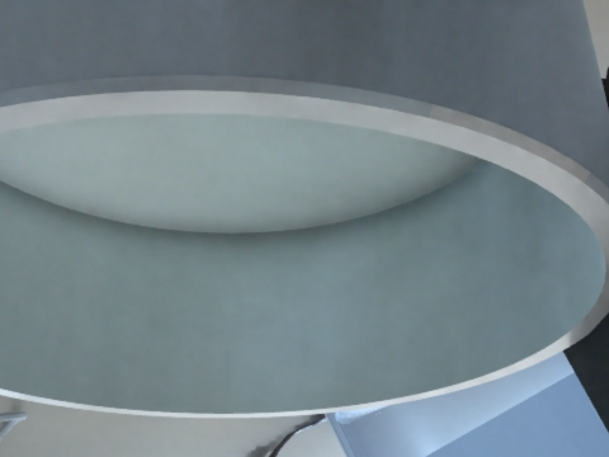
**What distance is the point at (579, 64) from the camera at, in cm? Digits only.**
6.2

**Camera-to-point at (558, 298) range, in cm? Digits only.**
8.3

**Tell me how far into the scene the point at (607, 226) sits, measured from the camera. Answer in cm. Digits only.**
6.2

